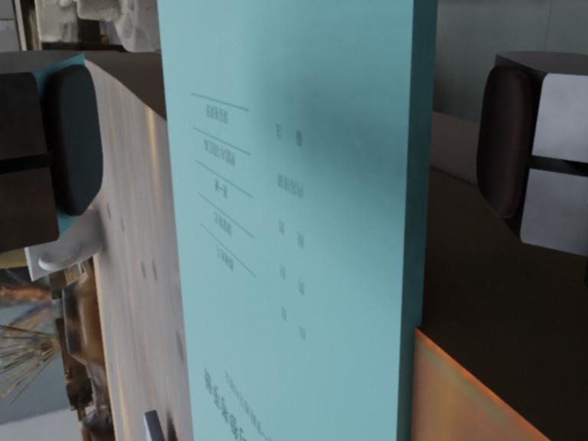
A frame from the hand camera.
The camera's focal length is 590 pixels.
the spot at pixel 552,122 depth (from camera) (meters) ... 0.107
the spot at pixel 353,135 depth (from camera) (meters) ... 0.132
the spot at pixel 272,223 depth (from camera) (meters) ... 0.186
